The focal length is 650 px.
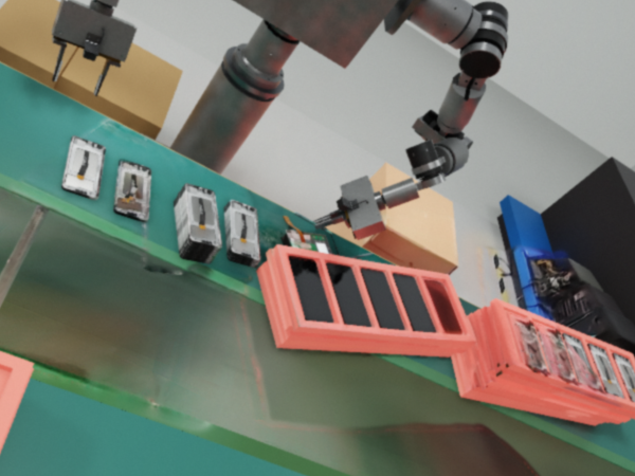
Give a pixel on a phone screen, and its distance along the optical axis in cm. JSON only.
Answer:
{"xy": [312, 296], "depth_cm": 138.6}

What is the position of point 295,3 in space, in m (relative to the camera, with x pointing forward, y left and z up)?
(1.408, 0.047, 0.507)

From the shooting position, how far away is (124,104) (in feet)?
6.996

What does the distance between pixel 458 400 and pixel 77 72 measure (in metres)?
1.549

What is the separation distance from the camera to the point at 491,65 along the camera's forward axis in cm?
150.6

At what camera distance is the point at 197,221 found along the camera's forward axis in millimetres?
1378

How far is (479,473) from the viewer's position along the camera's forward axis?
149.2 cm

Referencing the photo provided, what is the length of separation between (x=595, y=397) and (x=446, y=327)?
0.417 m

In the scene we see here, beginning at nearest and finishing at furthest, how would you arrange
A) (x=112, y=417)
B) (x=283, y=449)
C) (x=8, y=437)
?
(x=8, y=437)
(x=112, y=417)
(x=283, y=449)

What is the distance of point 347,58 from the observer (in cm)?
149.4

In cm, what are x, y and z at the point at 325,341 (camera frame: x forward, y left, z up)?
(139.4, -1.7, -22.1)

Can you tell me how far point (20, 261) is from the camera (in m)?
1.139

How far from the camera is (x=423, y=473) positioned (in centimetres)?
139.2

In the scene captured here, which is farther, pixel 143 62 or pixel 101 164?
pixel 143 62

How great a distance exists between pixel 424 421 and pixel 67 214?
902mm

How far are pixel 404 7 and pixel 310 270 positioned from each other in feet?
1.983

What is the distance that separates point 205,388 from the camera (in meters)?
1.204

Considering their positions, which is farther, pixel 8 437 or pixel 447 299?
pixel 447 299
